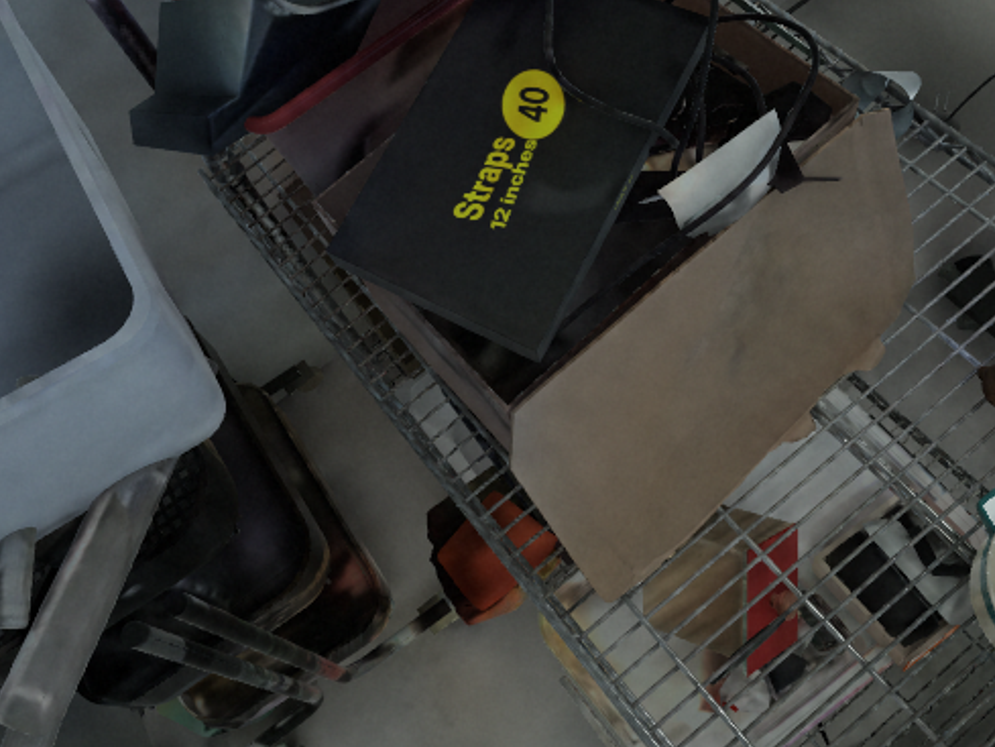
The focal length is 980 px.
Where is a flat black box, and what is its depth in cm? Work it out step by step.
Pixel: (479, 251)
Edges: (415, 99), (621, 207)
Size in the image = sqrt((621 - 415)^2 + (207 - 99)^2) = 233 px
Real size ≈ 15.9 cm
Depth = focal length * real size / size in the image = 980 * 15.9 / 233 = 66.9 cm
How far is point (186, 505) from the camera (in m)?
0.944
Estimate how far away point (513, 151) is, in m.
0.647
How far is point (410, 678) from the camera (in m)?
1.451
